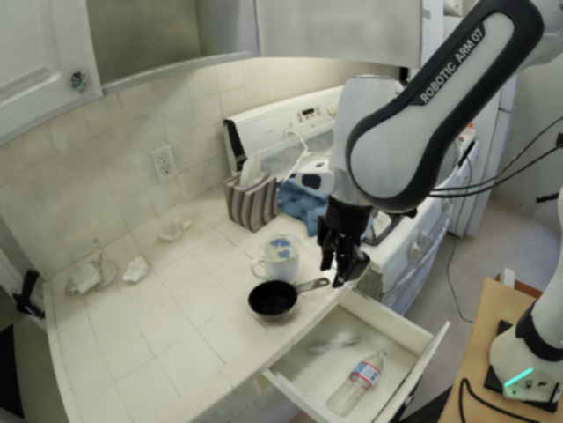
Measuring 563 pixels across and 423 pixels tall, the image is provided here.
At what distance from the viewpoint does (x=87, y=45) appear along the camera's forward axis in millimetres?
307

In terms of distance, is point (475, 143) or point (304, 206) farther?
point (475, 143)

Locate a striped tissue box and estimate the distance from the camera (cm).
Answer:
[259,211], 74.4 cm

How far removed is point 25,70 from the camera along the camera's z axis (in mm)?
247

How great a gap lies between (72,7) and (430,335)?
38.03 inches

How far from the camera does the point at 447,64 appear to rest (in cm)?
16.6

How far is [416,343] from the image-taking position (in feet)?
1.865

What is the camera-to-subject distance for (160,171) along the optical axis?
80.6 centimetres

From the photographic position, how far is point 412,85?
0.193 m

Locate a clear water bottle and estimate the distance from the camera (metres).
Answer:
(365, 373), 0.517 metres

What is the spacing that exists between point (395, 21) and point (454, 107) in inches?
9.75

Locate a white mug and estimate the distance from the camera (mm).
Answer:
(280,254), 626 mm

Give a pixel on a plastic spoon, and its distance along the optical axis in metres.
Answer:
(315, 349), 0.629 metres

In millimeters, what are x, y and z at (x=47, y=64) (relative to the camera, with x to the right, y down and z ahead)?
(-373, -233, 271)

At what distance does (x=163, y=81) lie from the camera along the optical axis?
69.3 cm

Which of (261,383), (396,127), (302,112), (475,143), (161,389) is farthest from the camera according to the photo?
(475,143)

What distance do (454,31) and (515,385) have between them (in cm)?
58.6

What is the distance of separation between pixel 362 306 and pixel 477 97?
614 mm

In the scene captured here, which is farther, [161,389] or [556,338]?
[161,389]

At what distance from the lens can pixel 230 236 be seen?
0.756 metres

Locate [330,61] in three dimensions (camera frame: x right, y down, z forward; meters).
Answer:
(0.233, -0.717, 1.150)
